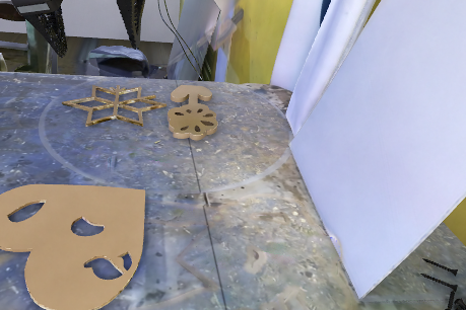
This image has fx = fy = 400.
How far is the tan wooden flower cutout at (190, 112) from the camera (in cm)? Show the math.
True size: about 7.7 cm
Edges: (167, 112), (214, 112)
Apparent size = 214 - 167 = 47 px
Depth = focal length * true size / apparent size = 400 * 7.7 / 47 = 65.5 cm
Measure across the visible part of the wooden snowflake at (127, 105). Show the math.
True size: about 15.5 cm
Edges: (67, 105), (166, 105)
Apparent size = 166 - 67 = 99 px
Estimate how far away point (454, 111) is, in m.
0.38
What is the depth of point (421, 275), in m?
0.43
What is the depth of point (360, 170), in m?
0.46
